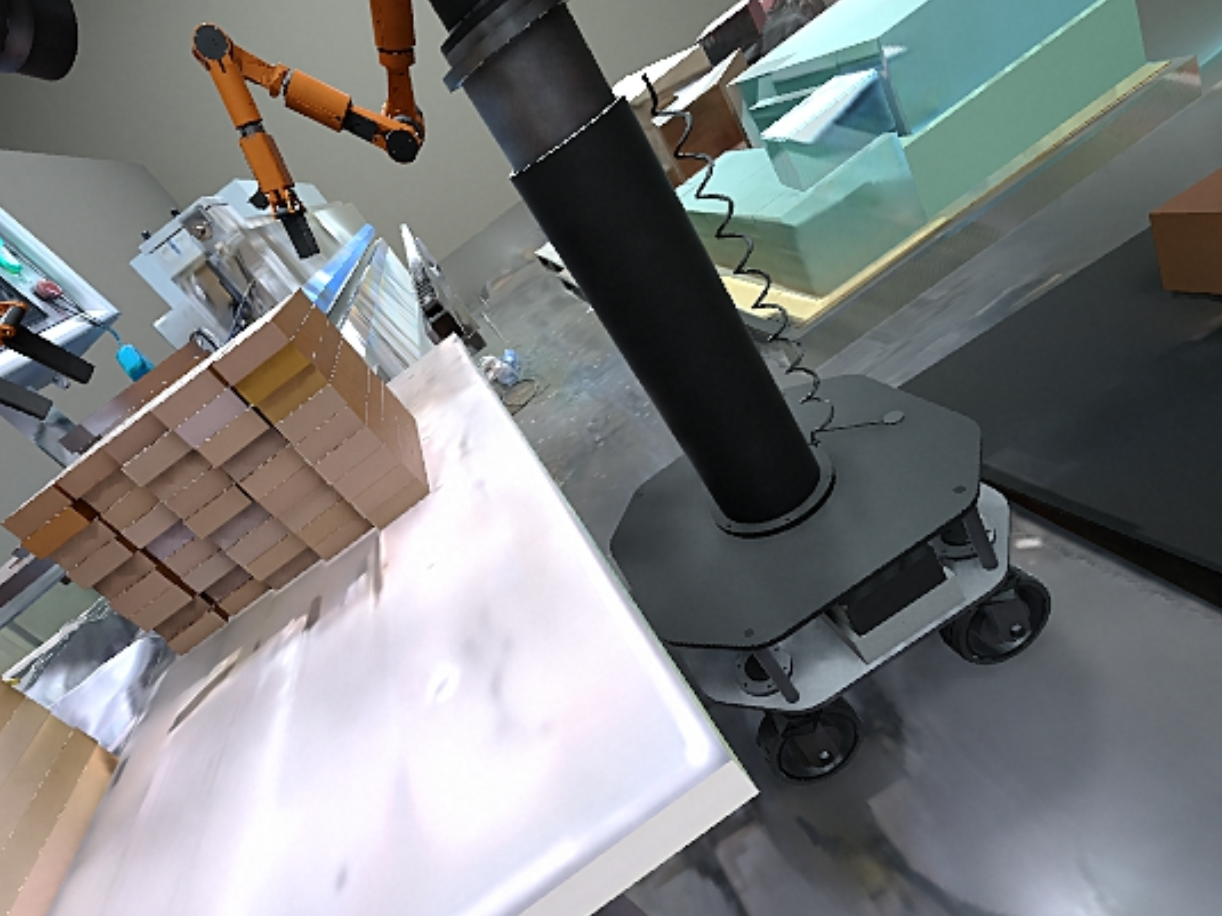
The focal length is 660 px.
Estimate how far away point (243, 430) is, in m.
0.425
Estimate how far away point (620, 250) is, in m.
0.741
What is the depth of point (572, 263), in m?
0.783
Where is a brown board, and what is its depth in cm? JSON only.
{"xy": [140, 391], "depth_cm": 66.8}
